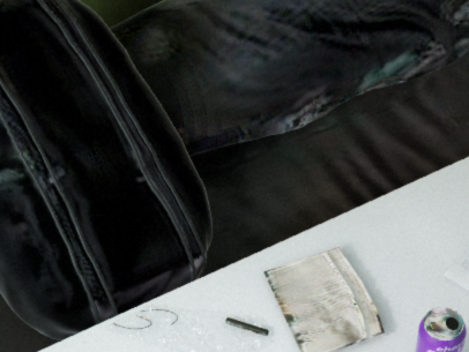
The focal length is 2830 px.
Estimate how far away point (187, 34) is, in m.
4.422
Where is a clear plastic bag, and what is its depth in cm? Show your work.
Location: (233, 337)
Edges: (112, 322), (264, 347)
Size in pixels = sqrt((264 - 112)**2 + (347 - 322)**2) = 154 px
Physical size ~ 21.9 cm
Depth = focal length * physical size / size in pixels = 2830 * 21.9 / 154 = 402.4 cm
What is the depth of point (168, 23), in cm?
442.6
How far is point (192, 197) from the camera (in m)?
4.195
